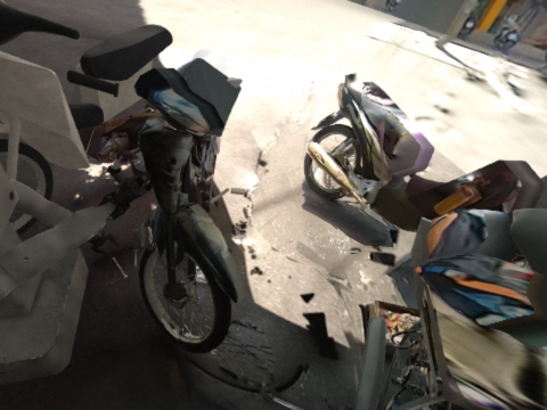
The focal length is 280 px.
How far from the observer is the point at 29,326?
3.299 ft

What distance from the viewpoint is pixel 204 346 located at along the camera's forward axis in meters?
1.131

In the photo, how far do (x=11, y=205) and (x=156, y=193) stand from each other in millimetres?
404

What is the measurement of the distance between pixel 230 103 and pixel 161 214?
19.65 inches

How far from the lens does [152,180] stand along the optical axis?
0.966m

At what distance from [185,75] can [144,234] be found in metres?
0.679

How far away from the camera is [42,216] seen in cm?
120.2

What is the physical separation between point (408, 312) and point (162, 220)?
1.415m

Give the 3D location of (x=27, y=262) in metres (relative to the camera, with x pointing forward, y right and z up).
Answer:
(0.810, -0.716, -0.165)

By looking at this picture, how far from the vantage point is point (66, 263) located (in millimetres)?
1199

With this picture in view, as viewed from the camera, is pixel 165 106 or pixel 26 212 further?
pixel 26 212

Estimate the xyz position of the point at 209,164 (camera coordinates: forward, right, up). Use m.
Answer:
(1.517, -0.359, 0.219)

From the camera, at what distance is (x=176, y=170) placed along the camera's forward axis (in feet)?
3.092

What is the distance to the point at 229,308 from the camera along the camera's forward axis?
1.061 m

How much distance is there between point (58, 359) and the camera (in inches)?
40.73

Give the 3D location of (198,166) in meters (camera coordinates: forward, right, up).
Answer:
(1.488, -0.407, 0.203)

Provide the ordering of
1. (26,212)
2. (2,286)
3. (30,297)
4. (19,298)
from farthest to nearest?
(26,212), (30,297), (19,298), (2,286)

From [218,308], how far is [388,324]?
3.246 feet

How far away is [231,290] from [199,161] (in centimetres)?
77.2

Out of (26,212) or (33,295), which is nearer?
(33,295)

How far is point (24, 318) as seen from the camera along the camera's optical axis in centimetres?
102.0

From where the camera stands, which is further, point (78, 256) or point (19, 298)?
point (78, 256)

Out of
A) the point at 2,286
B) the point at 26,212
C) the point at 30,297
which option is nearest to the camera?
the point at 2,286
